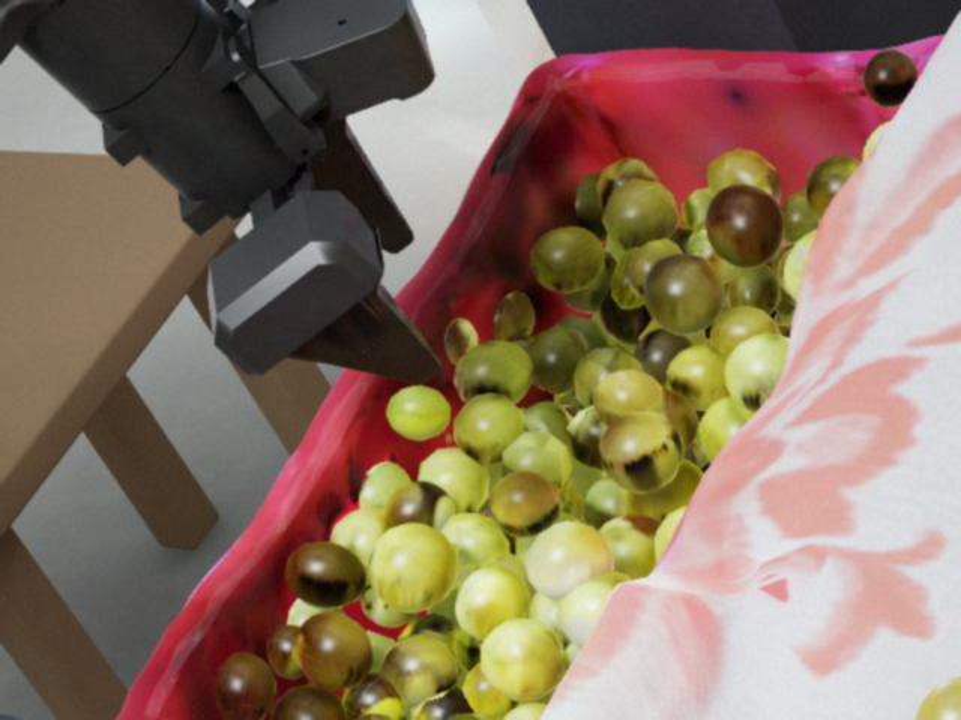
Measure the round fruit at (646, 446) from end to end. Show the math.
Physical span ≈ 3.2 cm
Opposite edges: (612, 480), (671, 422)
Span in the image = √((671 − 612)² + (480 − 422)²) = 83 px
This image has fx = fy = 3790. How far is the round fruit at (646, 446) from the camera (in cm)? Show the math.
Depth = focal length × physical span / span in the image = 3790 × 3.2 / 83 = 146.1 cm
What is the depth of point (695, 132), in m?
1.62
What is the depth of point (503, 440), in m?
1.53
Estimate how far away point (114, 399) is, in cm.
201.9
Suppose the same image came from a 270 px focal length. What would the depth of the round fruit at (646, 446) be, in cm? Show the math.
Depth = focal length × physical span / span in the image = 270 × 3.2 / 83 = 10.4 cm
